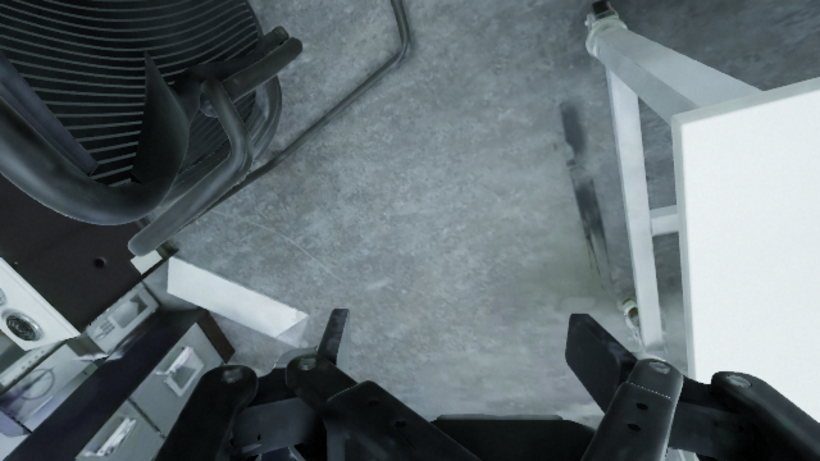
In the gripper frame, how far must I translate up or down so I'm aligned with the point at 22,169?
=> up by 5.8 cm
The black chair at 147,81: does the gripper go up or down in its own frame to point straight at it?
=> up
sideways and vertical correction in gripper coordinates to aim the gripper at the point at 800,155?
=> right by 24.4 cm; up by 6.3 cm
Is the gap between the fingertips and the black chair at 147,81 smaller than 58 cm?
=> yes
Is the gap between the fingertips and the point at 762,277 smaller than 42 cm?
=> yes
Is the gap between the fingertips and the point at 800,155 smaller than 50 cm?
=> yes
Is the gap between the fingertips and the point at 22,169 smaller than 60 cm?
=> yes
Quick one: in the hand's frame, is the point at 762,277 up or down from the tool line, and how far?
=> down by 3.3 cm
